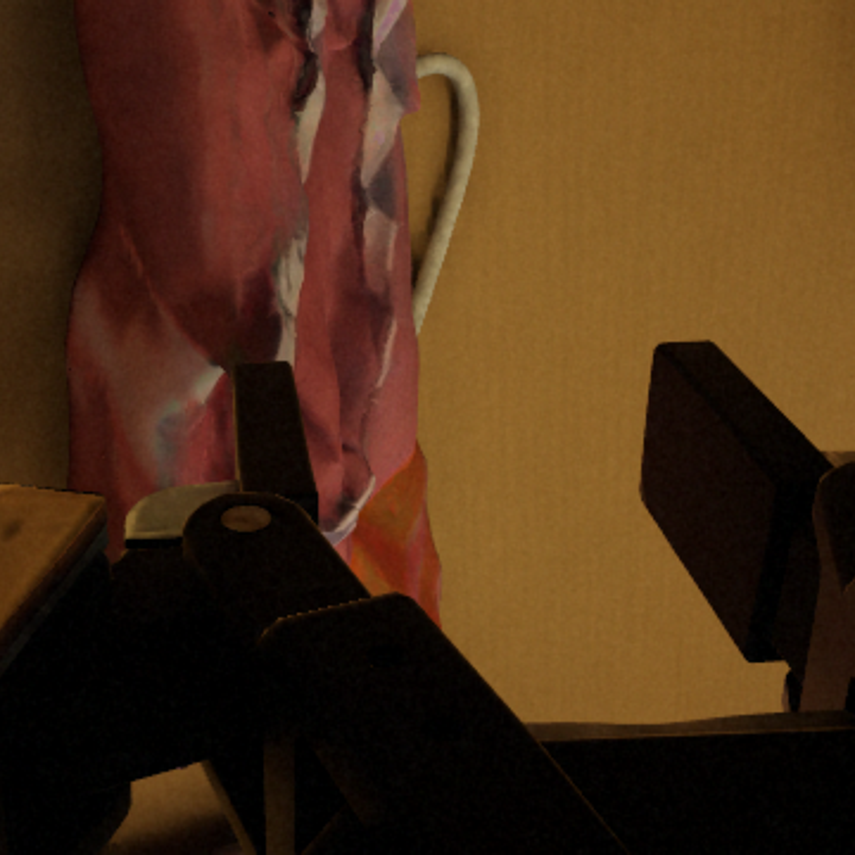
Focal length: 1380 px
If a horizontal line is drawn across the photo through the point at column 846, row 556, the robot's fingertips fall above it.
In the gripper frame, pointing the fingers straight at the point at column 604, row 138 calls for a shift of 0.08 metres to the right and 0.02 metres down.
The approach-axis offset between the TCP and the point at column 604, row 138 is 0.22 metres.
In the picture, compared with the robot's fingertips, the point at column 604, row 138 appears higher.
